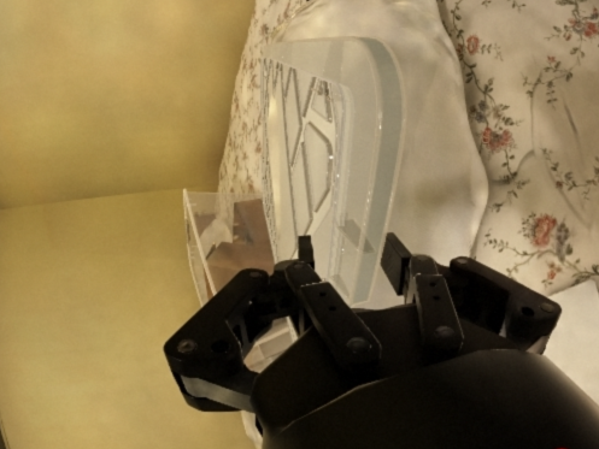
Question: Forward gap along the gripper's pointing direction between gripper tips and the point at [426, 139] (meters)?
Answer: 0.113 m from the fingertips.

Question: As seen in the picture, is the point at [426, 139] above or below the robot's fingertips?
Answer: The point at [426, 139] appears above the robot's fingertips in the picture.

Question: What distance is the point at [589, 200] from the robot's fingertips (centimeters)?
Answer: My estimate: 25.6 cm.

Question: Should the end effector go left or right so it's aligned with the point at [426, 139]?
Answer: The point at [426, 139]? right.

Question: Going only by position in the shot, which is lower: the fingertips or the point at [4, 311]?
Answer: The point at [4, 311] is lower in the shot.

